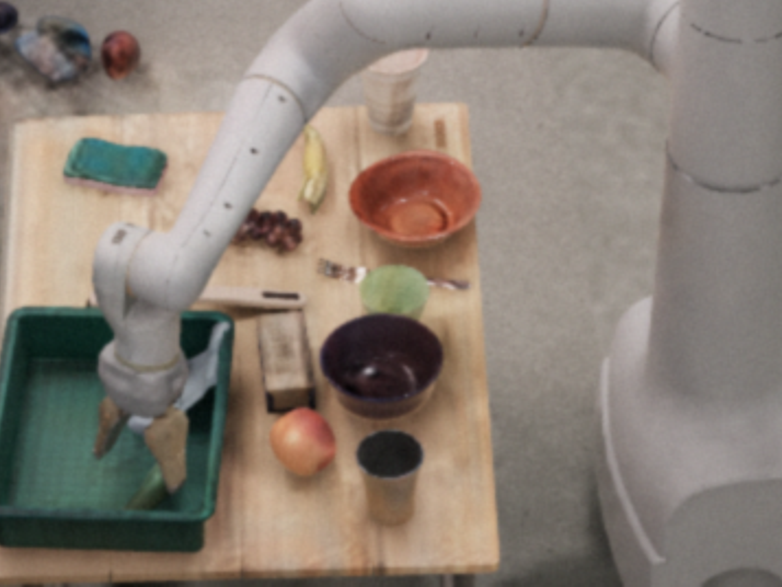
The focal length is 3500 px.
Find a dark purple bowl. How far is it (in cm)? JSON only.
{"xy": [391, 360], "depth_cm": 417.6}
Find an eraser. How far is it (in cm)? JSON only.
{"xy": [290, 331], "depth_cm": 417.5}
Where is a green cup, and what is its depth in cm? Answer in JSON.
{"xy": [377, 294], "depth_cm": 423.6}
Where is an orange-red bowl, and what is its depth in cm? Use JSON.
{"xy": [401, 193], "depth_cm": 439.8}
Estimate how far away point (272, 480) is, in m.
4.053
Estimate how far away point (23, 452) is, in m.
4.091
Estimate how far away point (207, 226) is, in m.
3.824
